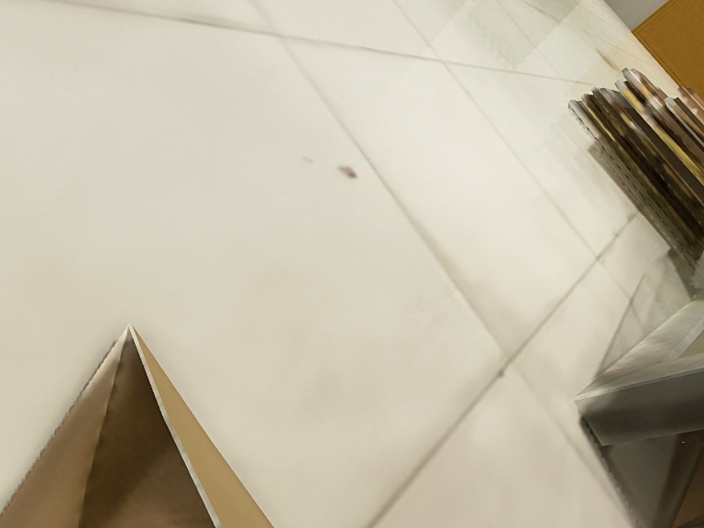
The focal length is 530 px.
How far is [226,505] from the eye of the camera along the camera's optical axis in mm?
129

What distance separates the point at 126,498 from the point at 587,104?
108.4cm

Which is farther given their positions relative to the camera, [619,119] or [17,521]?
[619,119]

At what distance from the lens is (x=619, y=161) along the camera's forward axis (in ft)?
3.279

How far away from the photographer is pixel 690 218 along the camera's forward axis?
0.981 metres

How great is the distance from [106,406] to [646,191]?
1.040m

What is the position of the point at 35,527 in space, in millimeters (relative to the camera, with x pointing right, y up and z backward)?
(-90, -75, -149)

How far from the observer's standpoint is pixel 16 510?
0.148m

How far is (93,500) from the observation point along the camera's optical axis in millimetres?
161

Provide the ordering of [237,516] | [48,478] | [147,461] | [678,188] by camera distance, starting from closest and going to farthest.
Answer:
[237,516], [48,478], [147,461], [678,188]

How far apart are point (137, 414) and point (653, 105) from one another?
1.073 metres

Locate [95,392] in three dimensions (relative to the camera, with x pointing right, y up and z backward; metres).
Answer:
(-0.086, -0.043, -0.177)

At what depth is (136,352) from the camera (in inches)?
7.58

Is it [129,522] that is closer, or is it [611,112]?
[129,522]

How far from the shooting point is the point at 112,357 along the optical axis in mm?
186

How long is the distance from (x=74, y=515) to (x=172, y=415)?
0.046 meters

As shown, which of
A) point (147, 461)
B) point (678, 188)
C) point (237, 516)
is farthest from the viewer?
point (678, 188)

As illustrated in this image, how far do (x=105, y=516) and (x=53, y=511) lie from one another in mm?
15

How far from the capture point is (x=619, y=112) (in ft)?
3.304

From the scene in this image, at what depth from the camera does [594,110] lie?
40.35 inches

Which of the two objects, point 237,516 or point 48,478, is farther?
point 48,478

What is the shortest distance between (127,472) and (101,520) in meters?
0.016

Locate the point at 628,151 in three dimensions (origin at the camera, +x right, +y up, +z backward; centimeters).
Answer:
(52.6, 21.4, -100.8)
